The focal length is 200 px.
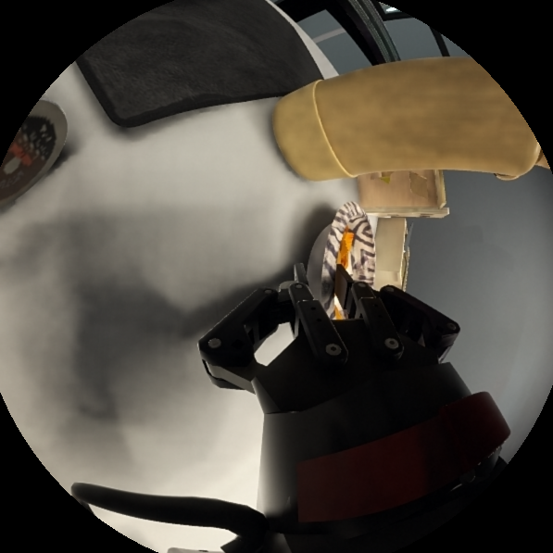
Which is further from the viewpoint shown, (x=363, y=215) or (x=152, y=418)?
(x=363, y=215)

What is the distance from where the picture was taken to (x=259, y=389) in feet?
0.207

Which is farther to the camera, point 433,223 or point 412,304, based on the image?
point 433,223

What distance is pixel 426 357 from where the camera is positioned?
2.64 inches

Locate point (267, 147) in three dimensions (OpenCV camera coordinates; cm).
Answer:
(-0.7, -10.0, 13.7)

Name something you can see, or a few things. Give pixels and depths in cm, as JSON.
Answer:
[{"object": "tan water bottle", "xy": [384, 131], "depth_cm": 9.2}]

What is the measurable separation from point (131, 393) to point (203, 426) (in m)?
0.063

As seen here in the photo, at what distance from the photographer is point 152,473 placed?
0.253 ft

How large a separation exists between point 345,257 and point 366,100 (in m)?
0.182

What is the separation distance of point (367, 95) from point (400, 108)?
2.2cm

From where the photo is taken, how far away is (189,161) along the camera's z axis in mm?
95

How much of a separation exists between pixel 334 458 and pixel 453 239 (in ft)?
5.465

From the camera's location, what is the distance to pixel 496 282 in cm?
82.9

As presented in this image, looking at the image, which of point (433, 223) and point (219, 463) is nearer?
point (219, 463)

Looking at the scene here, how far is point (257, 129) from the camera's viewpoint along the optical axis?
12.8cm

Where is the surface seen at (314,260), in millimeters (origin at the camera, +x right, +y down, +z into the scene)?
(32, -13, 172)

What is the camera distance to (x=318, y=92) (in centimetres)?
10.1

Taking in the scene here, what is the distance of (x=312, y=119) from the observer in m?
0.111
